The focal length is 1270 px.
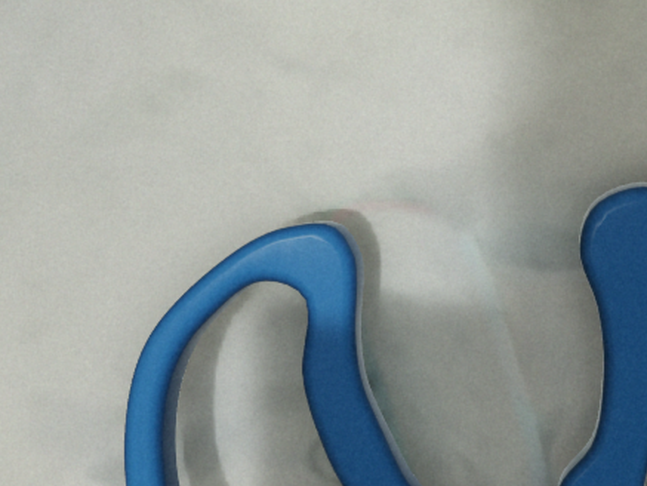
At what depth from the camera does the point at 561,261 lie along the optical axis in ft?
0.747

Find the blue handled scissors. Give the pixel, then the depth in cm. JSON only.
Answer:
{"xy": [624, 243], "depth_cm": 20.8}

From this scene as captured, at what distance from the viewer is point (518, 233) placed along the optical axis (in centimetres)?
22.9

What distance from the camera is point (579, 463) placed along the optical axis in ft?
0.713

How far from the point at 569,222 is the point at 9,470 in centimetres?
12.1

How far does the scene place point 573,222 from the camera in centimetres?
22.5

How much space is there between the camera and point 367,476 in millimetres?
220

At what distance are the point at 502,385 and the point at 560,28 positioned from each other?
6.7 cm

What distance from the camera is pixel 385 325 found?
0.785 feet

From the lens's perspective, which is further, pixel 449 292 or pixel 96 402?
pixel 96 402

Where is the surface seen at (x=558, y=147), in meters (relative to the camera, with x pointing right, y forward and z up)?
(0.042, 0.223, 0.017)

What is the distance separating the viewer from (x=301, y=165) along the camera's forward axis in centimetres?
23.6

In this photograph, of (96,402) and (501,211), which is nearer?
(501,211)

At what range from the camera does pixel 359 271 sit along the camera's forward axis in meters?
0.216

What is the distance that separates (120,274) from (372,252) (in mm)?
50

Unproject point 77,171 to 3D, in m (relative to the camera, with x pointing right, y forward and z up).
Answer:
(-0.046, 0.247, 0.014)
